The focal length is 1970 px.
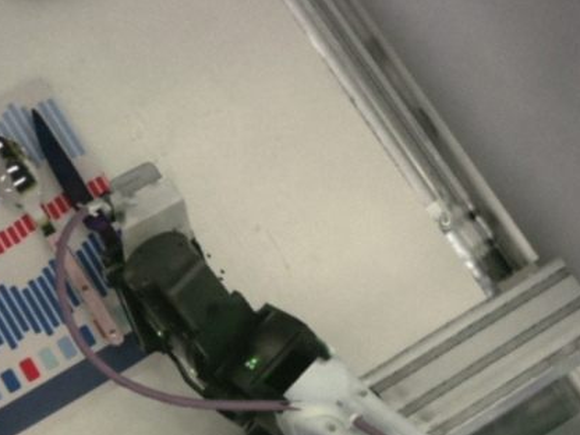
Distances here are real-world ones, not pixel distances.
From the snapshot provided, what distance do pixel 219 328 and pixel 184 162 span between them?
32.3 centimetres

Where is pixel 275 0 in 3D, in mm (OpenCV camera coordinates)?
(-14, -200, 1817)

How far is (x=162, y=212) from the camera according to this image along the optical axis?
1.54 m

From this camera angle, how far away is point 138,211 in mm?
1532

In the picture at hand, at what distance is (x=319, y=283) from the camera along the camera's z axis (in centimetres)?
173.3

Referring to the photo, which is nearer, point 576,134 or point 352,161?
point 576,134

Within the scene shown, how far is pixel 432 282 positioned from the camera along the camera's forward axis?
1.74 m

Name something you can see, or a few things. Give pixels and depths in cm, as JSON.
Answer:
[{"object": "spoon", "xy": [24, 194], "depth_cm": 173.2}]

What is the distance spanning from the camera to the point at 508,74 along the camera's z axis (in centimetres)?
165.0

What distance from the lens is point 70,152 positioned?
175.0cm

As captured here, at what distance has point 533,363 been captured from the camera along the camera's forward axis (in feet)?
5.68

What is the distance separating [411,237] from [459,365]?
12.2 cm

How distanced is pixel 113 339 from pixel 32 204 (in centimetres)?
14.3

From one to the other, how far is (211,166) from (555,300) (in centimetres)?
32.9

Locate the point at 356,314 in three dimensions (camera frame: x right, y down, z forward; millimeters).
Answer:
(58, 85, 1727)

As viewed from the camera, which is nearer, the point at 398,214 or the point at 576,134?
the point at 576,134

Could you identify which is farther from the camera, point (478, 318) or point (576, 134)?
point (478, 318)

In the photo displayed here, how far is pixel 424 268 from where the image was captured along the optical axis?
1746 millimetres
